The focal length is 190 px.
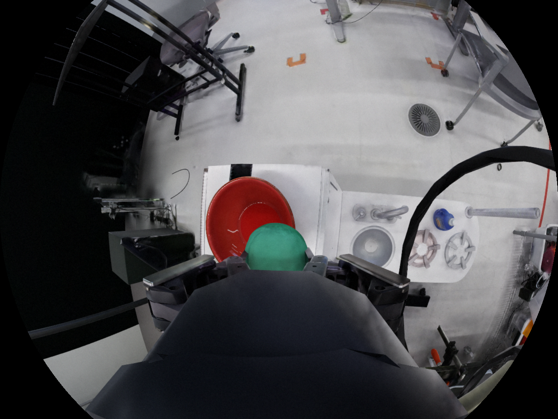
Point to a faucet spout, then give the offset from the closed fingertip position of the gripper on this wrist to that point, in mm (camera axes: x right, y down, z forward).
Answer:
(403,211), offset (324, -41, 248)

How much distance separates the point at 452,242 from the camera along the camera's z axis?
0.479 m

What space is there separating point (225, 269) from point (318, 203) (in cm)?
20.2

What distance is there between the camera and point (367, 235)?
0.654m

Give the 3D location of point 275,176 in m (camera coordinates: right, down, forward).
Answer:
(-0.006, -0.055, 0.321)

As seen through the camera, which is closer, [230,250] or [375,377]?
[375,377]

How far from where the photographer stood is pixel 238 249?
13.06 inches

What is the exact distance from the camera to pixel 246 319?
1.08 inches

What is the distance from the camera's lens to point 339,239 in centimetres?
64.3

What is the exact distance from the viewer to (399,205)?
22.26 inches

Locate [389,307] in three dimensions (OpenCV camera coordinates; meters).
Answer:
(0.054, 0.048, 0.074)

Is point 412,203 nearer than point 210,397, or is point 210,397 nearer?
point 210,397

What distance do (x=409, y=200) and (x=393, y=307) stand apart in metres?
0.617

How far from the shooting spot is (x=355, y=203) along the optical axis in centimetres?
62.2

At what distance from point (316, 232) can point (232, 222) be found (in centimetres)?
15.0

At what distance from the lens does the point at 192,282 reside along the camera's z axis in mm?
102

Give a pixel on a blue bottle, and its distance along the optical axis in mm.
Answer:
(442, 217), 443 mm

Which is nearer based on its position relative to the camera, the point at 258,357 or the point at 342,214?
the point at 258,357

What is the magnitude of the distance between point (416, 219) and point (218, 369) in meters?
0.105
